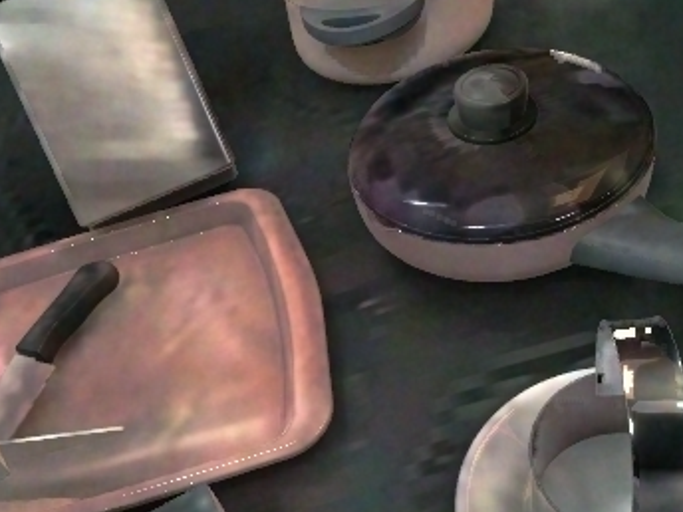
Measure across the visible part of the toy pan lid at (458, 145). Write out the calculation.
Actual size ≈ 11.0 cm
Endpoints: (349, 145), (652, 145)
Size in the image = 652 - 349 = 303 px
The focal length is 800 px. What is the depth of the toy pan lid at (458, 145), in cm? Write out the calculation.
Distance = focal length * actual size / size in the image = 800 * 11.0 / 303 = 29.0 cm
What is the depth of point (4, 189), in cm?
43.6
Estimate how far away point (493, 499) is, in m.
0.239
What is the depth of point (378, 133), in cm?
31.3
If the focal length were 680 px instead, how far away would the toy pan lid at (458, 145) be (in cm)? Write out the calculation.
Distance = focal length * actual size / size in the image = 680 * 11.0 / 303 = 24.7 cm
